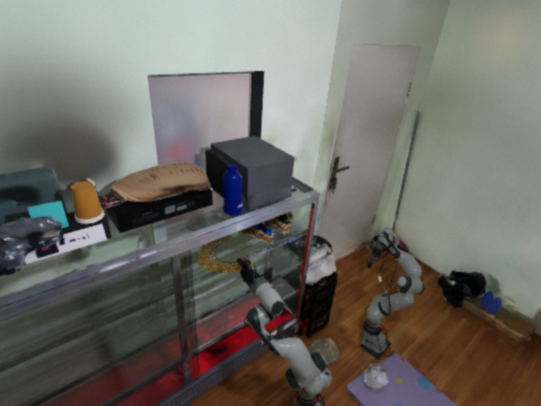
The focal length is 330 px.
Can you tell me whether the white door near (x=387, y=90) or the black flat box near (x=186, y=201) is closer to the camera? Return JSON.
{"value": "black flat box"}
How much distance separates the camera from the brown paper bag near (x=161, y=178) (meters)? Return JSON.
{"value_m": 1.50}
Depth estimate for point (x=286, y=226), please. Use meters. Return JSON.
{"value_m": 1.94}
Distance of the brown paper bag near (x=161, y=178) relative to the white door near (x=387, y=90) (meters)? Return JSON.
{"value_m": 1.96}
